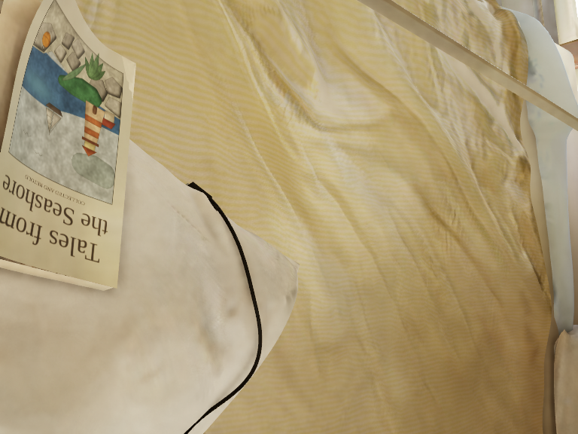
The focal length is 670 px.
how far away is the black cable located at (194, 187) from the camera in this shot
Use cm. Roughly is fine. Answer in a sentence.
The image puts the black cable located at (194, 187) at a depth of 65 centimetres.

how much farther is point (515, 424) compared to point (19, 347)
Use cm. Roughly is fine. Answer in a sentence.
The difference in camera distance, point (515, 424) minus point (19, 347), is 90 centimetres.

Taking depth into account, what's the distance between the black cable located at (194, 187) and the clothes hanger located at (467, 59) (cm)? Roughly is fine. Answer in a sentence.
Taking depth into account, the black cable located at (194, 187) and the clothes hanger located at (467, 59) are 36 centimetres apart.

